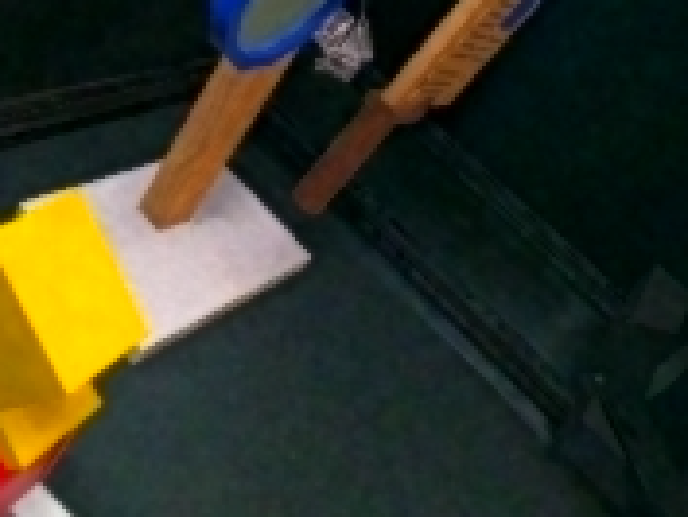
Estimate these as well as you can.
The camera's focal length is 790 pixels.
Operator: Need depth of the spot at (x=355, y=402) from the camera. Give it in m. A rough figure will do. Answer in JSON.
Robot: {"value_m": 0.45}
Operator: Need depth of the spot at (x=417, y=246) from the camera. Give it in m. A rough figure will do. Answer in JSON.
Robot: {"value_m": 0.56}
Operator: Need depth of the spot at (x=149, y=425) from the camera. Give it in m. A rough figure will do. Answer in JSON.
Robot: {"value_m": 0.36}
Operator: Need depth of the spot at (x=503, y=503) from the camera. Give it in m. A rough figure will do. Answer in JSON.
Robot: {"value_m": 0.46}
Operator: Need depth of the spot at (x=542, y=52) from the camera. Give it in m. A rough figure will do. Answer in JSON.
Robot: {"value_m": 0.66}
